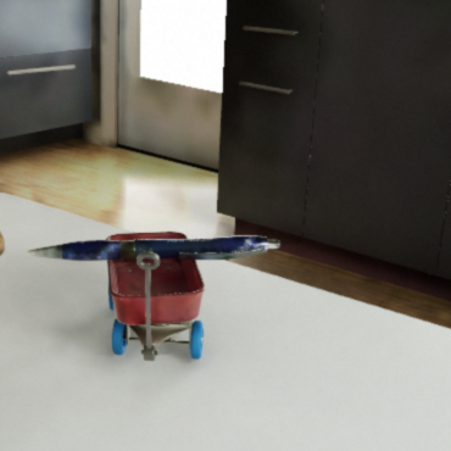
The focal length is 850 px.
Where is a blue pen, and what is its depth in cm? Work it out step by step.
Pixel: (211, 250)
Edges: (26, 254), (280, 245)
Span in the image = √((280 - 26)² + (254 - 245)²) = 254 px
Physical span ≈ 14.3 cm
Distance from the camera = focal length · physical span / span in the image = 850 · 14.3 / 254 = 47.9 cm
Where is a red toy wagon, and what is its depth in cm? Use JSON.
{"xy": [160, 291], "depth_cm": 48.3}
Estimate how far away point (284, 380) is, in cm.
44.8
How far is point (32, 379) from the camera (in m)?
0.438
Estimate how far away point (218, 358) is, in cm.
46.7
